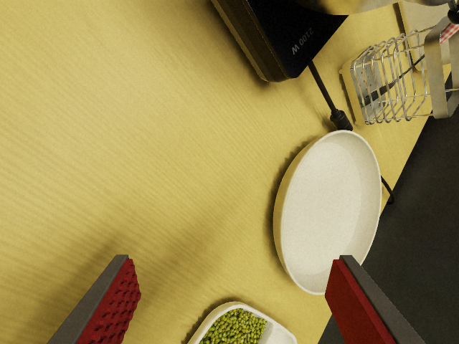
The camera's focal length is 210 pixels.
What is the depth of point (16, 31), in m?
0.128
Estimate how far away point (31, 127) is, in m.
0.135
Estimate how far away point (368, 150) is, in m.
0.295
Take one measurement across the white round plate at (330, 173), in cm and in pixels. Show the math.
True span ≈ 21.1 cm
Opposite edges: (310, 293), (343, 129)
Span in pixels = sqrt((343 - 310)^2 + (293 - 129)^2) = 167 px
